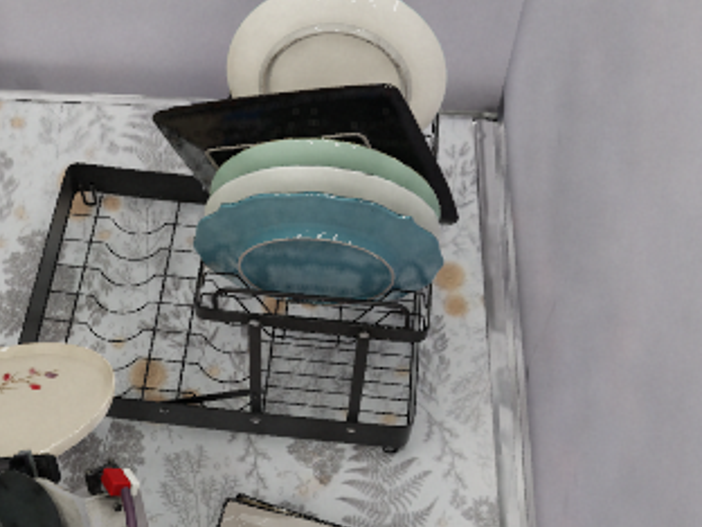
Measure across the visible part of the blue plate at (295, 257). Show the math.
Real size ≈ 20.4 cm
Opposite edges: (196, 232), (443, 255)
Size in the image = √((443 − 196)² + (255 − 232)²) = 248 px
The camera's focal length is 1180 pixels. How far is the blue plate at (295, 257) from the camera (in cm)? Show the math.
Distance from the camera = focal length × real size ÷ size in the image = 1180 × 20.4 ÷ 248 = 97.1 cm
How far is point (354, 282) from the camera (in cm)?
100.3
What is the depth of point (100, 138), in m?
1.436
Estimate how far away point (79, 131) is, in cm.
144.1
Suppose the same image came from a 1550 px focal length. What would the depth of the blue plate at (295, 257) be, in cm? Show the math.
Distance from the camera = focal length × real size ÷ size in the image = 1550 × 20.4 ÷ 248 = 127.5 cm
